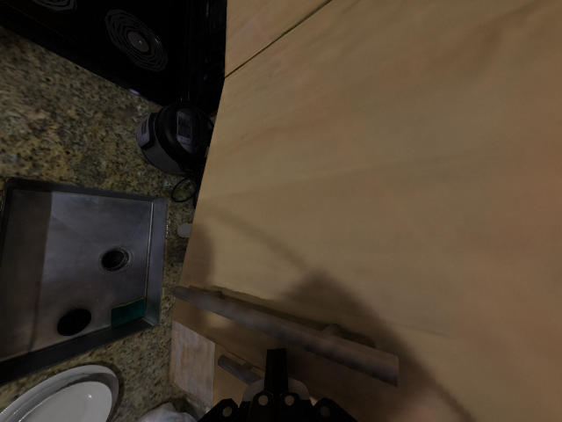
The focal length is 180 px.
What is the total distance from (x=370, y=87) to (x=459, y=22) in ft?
0.22

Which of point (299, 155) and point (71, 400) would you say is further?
point (71, 400)

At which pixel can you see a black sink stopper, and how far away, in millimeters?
[68,323], 627 millimeters

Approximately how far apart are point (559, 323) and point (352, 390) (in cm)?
10.5

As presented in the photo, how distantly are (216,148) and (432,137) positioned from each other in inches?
10.51

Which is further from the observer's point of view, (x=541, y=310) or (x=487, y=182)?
(x=487, y=182)

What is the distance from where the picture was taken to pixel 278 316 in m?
0.15

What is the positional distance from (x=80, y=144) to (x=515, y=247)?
94.0 centimetres

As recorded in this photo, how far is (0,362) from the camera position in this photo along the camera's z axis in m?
0.52

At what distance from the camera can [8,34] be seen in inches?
19.05

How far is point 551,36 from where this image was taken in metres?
0.10

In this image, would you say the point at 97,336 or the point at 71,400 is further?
the point at 97,336

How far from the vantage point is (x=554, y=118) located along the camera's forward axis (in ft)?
0.31

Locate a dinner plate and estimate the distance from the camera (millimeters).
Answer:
(107, 373), 582 millimeters

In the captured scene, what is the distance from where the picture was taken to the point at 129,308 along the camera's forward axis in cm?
76.3

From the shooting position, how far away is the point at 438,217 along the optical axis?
11.0cm

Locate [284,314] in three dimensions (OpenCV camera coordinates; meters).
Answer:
(0.003, 0.085, 0.149)

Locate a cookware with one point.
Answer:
(197, 131)

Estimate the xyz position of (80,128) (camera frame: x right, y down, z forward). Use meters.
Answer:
(-0.652, -0.267, 0.583)

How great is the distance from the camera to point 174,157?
635 millimetres
